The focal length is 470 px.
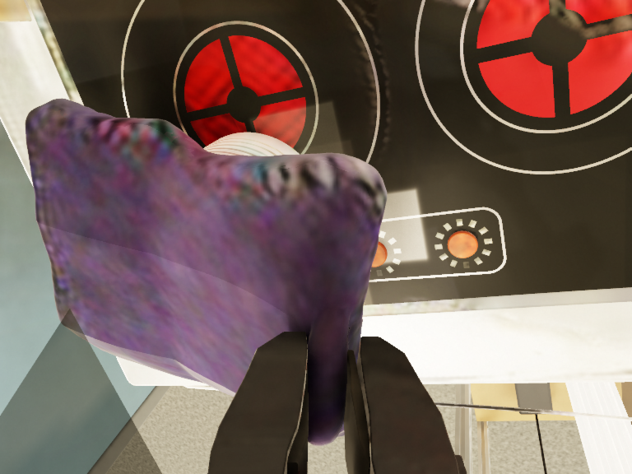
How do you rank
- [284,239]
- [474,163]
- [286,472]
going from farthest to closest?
[474,163], [284,239], [286,472]

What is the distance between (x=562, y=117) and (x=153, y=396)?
47.2 cm

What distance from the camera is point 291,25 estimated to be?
0.563 feet

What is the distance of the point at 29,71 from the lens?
213 millimetres

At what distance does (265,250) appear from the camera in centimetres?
11.9

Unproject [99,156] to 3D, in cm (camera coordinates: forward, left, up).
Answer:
(13.7, 6.3, 2.3)

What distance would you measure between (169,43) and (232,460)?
6.41 inches

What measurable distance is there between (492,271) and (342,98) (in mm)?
92

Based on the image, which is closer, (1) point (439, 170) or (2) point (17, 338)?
(1) point (439, 170)

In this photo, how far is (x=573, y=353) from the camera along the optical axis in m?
0.20

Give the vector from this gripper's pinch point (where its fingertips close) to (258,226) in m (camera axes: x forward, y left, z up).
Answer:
(0.002, 0.017, 0.036)

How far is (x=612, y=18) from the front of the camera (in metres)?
0.15

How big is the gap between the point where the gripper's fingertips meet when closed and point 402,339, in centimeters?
11.3

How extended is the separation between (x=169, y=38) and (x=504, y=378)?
20.6cm

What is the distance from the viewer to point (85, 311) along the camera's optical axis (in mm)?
156

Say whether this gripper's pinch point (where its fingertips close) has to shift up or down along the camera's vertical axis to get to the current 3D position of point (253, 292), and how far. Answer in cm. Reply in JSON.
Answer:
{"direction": "up", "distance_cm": 1.9}

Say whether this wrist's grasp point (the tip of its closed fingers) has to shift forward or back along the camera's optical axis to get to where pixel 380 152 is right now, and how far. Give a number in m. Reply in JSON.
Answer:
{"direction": "forward", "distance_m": 0.065}

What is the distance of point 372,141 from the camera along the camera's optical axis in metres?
0.18

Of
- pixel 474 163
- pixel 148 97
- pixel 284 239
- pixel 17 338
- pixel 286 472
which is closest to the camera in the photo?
pixel 286 472

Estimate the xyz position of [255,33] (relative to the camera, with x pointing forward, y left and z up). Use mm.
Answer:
(176, 23, 76)

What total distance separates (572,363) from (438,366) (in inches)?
2.26

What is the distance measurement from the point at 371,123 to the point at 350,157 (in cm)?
6.0

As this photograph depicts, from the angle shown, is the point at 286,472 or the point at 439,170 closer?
the point at 286,472

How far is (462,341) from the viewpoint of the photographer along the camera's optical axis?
0.22 meters

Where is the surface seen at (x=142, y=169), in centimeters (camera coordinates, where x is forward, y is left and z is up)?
(13.5, 4.9, 1.9)

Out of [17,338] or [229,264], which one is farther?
[17,338]

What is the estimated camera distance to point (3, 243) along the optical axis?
363mm
